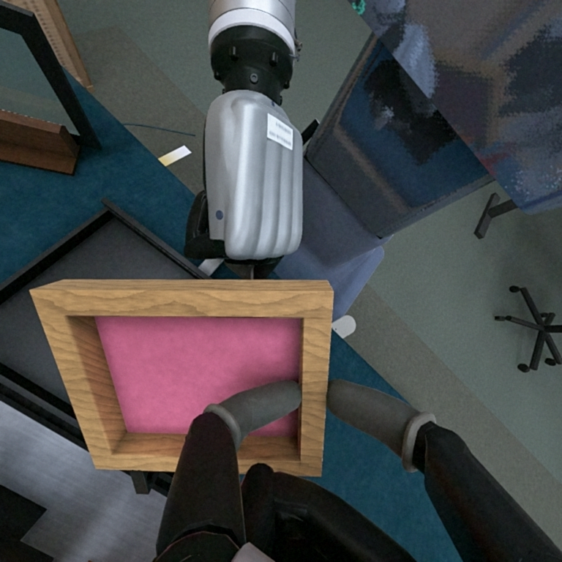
The depth at the spot at (89, 52) is 1.029 meters.
From where the picture was taken, the spot at (163, 85) is about 1.120 meters away.
The spot at (442, 371) is at a depth of 1.319 meters.
